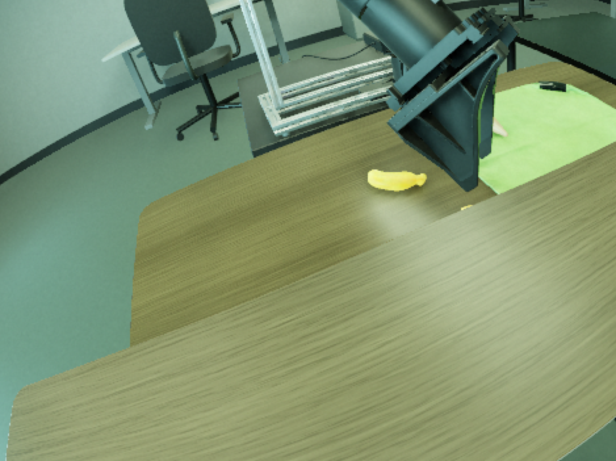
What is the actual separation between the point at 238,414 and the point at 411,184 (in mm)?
320

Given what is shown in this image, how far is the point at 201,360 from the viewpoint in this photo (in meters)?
0.164

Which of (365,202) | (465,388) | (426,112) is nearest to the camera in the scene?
(465,388)

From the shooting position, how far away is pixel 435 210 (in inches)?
14.83

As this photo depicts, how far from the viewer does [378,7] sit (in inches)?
9.26

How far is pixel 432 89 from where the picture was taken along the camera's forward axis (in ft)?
0.755

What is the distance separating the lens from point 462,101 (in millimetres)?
240

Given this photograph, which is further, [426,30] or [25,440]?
[426,30]

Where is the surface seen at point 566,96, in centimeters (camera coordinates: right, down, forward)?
(39.6, -20.9, 47.9)

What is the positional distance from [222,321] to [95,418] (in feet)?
0.269

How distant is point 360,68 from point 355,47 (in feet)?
0.774

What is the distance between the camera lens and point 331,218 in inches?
16.13

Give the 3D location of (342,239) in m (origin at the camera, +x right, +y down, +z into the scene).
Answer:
(0.034, 0.009, 0.382)

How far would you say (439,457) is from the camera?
0.355 feet

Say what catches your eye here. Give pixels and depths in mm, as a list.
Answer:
- yellow banana (388, 180): 406 mm

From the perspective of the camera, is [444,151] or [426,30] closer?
[426,30]

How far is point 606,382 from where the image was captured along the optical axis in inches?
4.09

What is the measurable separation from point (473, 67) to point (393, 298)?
0.489 ft
